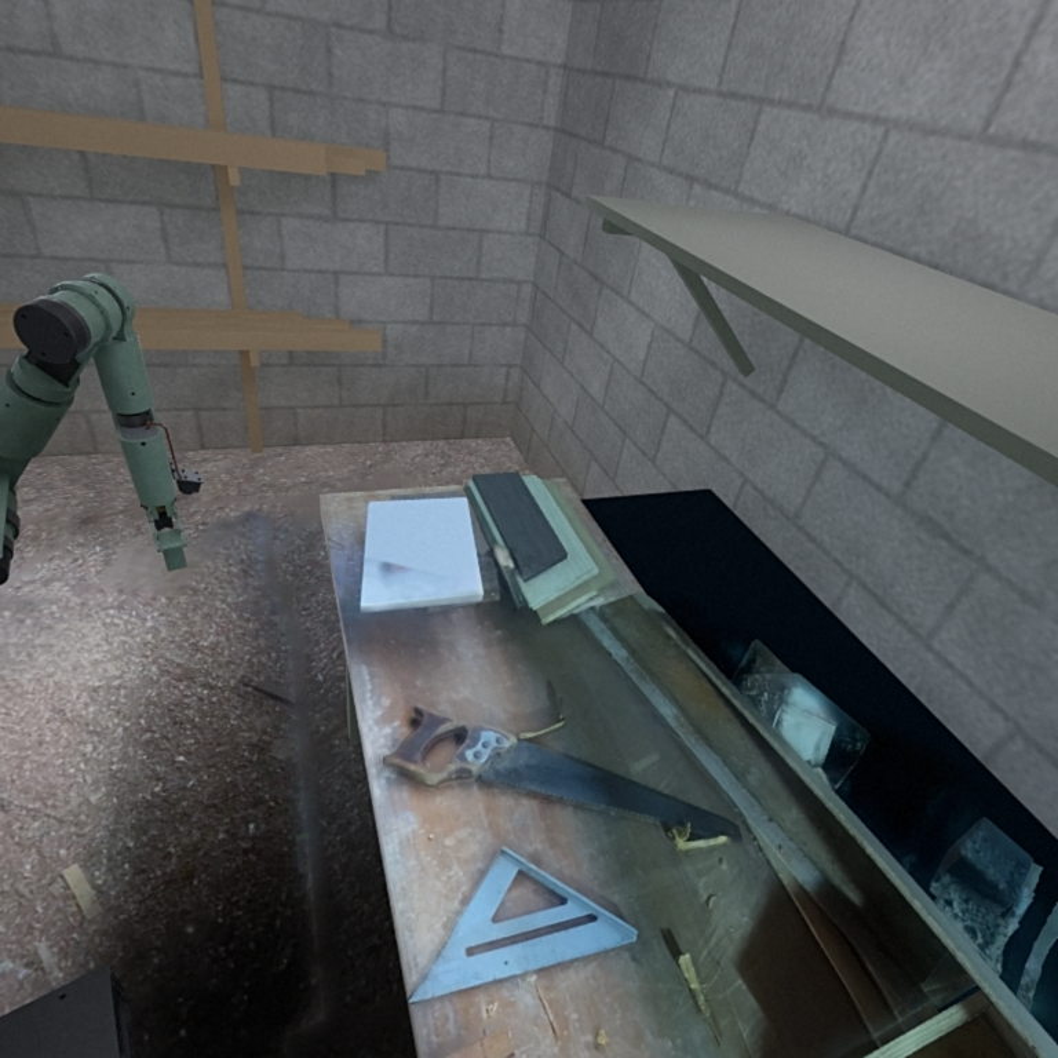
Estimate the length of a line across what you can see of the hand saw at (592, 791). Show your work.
Real size ≈ 47.4 cm
Edge pixels: (402, 741), (739, 830)
Apparent size = √((739 - 402)² + (830 - 741)²) = 349 px
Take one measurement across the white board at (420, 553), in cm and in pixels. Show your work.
Real size ≈ 19.2 cm
Edge pixels: (363, 557), (476, 551)
Apparent size = √((476 - 363)² + (557 - 551)²) = 113 px
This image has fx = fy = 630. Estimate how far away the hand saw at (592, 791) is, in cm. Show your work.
Distance = focal length × real size / apparent size = 630 × 47.4 / 349 = 85.6 cm
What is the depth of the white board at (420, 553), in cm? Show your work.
Distance = focal length × real size / apparent size = 630 × 19.2 / 113 = 107.0 cm
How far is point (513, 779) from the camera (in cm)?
86.3
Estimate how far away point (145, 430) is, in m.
0.727
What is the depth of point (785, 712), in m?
1.019
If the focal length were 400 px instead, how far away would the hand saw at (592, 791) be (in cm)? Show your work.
Distance = focal length × real size / apparent size = 400 × 47.4 / 349 = 54.3 cm
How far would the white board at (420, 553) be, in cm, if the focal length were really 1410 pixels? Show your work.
Distance = focal length × real size / apparent size = 1410 × 19.2 / 113 = 239.6 cm
